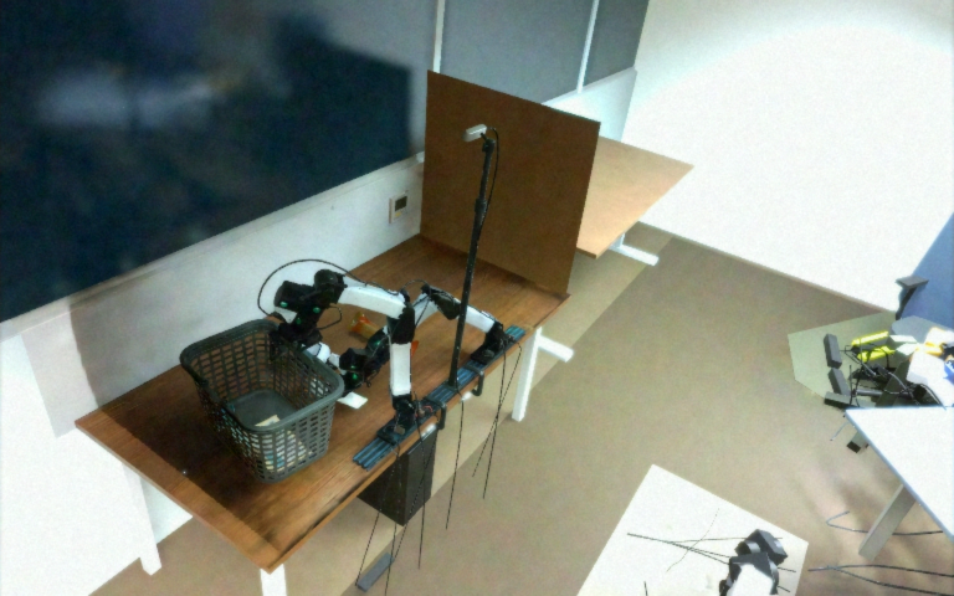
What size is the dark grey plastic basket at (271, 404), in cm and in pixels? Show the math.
True size ≈ 47.1 cm
Opposite edges: (215, 335), (322, 455)
Size in the image = √((322 − 215)² + (455 − 335)²) = 161 px
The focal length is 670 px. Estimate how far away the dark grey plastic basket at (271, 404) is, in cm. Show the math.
Depth = focal length × true size / size in the image = 670 × 47.1 / 161 = 196.0 cm
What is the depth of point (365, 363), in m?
2.014
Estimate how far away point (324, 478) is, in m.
1.907
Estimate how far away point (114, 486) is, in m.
2.215
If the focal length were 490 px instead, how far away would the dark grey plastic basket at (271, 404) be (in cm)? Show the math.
Depth = focal length × true size / size in the image = 490 × 47.1 / 161 = 143.3 cm
